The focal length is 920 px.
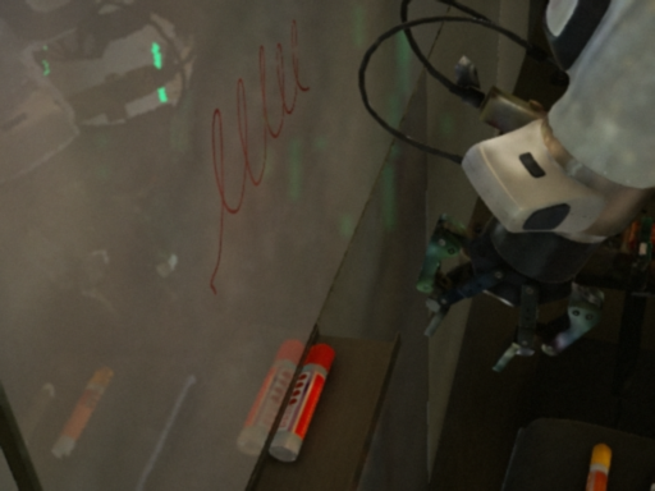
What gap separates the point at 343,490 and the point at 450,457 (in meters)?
1.203

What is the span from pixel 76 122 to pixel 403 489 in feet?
3.927

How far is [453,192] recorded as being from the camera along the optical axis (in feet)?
5.619

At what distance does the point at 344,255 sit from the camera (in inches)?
37.36

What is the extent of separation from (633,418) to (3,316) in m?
1.555

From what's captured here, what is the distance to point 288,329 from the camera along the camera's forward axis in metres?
0.775

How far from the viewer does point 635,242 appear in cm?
95.0

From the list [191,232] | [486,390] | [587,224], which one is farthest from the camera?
[486,390]

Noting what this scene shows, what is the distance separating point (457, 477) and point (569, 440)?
3.100 ft

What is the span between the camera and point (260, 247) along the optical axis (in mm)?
683

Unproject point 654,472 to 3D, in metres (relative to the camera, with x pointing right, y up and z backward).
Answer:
(0.312, -0.217, -0.882)

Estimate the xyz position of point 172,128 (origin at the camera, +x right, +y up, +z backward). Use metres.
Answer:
(-0.087, 0.065, -0.515)

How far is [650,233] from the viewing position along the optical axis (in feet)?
3.035

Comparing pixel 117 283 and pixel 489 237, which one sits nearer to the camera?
pixel 117 283

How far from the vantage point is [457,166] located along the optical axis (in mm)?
1727

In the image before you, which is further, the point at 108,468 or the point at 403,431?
the point at 403,431

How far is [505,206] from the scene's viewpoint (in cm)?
58.0
